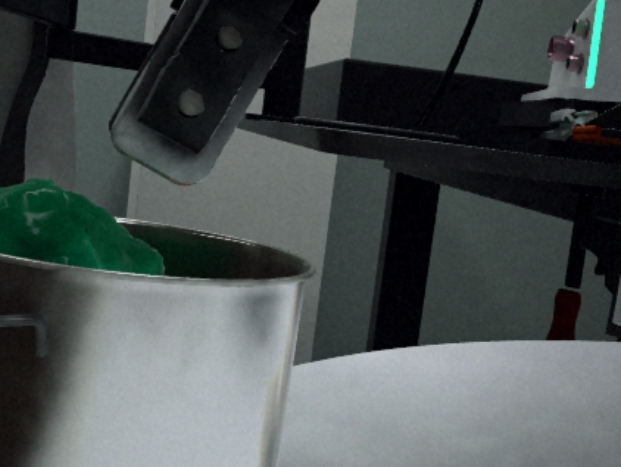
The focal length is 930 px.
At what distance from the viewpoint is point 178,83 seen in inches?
7.13

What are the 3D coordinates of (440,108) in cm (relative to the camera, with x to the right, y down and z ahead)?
(16.6, -16.0, 119.0)

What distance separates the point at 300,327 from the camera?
210.7 centimetres

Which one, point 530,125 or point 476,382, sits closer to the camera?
point 476,382

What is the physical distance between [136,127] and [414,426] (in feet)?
0.608

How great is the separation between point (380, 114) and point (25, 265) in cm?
102.5

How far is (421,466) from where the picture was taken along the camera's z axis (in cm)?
29.1

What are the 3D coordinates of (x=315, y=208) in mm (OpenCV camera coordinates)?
(11, -56, 2078)

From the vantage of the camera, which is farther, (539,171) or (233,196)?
(233,196)

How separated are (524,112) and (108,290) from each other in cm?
72.9

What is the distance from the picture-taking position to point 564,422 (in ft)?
1.196

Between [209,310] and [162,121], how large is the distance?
39 millimetres

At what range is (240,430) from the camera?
0.198 m

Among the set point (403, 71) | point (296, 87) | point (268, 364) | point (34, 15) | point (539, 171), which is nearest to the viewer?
point (268, 364)

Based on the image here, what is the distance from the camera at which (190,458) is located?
190 millimetres

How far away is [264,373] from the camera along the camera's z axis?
20.1cm

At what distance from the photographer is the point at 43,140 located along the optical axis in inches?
49.25

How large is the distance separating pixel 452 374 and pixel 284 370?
222 millimetres

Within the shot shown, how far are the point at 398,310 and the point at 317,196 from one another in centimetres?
50.5

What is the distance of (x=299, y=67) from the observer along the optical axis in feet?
3.000

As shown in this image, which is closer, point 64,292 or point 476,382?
point 64,292

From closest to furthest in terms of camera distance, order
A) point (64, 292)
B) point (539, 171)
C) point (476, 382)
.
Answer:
point (64, 292)
point (476, 382)
point (539, 171)

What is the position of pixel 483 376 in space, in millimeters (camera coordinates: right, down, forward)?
(79, 65, 424)
